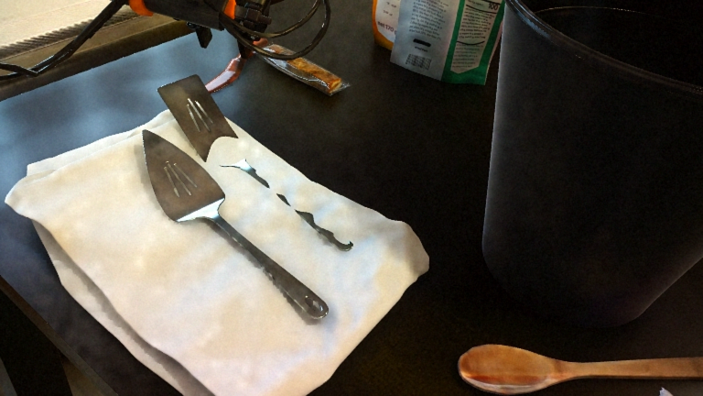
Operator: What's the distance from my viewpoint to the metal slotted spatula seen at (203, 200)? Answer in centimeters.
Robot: 60.8 centimeters
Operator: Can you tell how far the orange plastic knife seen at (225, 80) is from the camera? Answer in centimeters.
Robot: 82.0 centimeters
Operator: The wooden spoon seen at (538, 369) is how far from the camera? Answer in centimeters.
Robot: 52.0 centimeters
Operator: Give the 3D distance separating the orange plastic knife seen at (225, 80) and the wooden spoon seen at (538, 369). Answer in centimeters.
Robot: 53.3 centimeters
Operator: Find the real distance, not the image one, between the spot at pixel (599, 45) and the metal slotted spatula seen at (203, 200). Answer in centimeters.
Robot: 41.3 centimeters
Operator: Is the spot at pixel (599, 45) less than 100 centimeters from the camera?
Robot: Yes
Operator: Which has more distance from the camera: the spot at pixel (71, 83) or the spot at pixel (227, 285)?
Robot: The spot at pixel (71, 83)
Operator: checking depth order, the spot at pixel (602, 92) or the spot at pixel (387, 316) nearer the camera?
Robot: The spot at pixel (602, 92)
